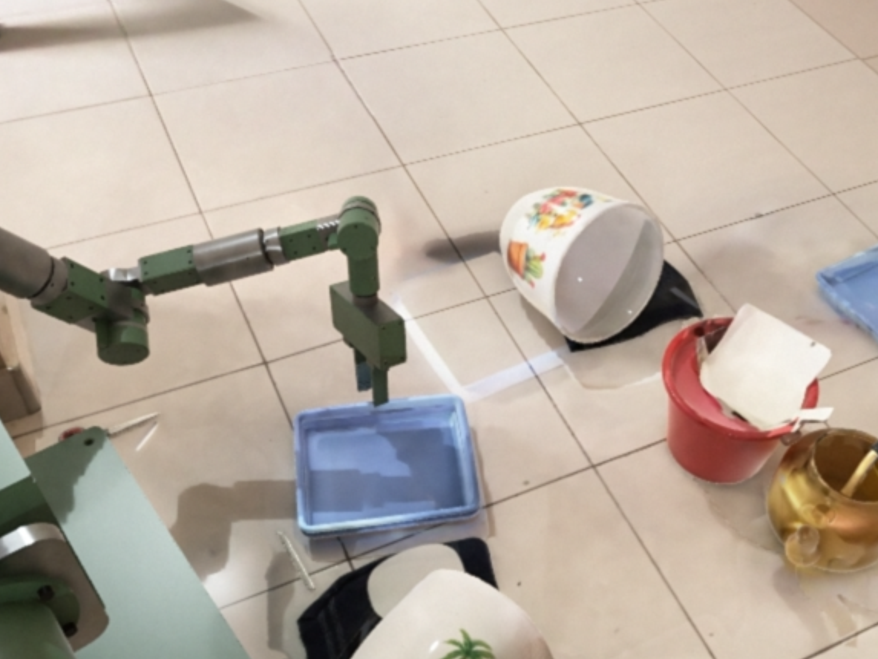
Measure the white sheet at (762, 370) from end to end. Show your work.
Actual size ~ 15.1 cm
Edges: (719, 343), (804, 396)
Apparent size = sqrt((804 - 719)**2 + (396 - 343)**2) = 100 px
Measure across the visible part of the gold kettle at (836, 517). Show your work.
Actual size ~ 20.8 cm
Edges: (830, 569), (849, 429)
Apparent size = sqrt((849 - 830)**2 + (569 - 429)**2) = 141 px
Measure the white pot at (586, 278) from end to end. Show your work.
Actual size ~ 28.2 cm
Edges: (526, 196), (643, 307)
Apparent size = sqrt((643 - 526)**2 + (307 - 196)**2) = 161 px
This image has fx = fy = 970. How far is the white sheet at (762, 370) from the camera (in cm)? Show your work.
Depth = focal length * actual size / apparent size = 970 * 15.1 / 100 = 146.5 cm
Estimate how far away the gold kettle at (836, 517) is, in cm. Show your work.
Depth = focal length * actual size / apparent size = 970 * 20.8 / 141 = 143.1 cm
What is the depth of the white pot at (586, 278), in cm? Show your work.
Depth = focal length * actual size / apparent size = 970 * 28.2 / 161 = 169.9 cm
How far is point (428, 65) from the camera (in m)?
2.22
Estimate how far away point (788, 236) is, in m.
1.94
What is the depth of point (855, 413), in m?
1.65
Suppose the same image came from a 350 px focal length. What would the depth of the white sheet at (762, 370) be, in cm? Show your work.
Depth = focal length * actual size / apparent size = 350 * 15.1 / 100 = 52.9 cm
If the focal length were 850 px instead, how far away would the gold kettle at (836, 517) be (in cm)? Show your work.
Depth = focal length * actual size / apparent size = 850 * 20.8 / 141 = 125.4 cm
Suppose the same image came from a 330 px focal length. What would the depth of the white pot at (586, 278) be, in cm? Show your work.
Depth = focal length * actual size / apparent size = 330 * 28.2 / 161 = 57.8 cm
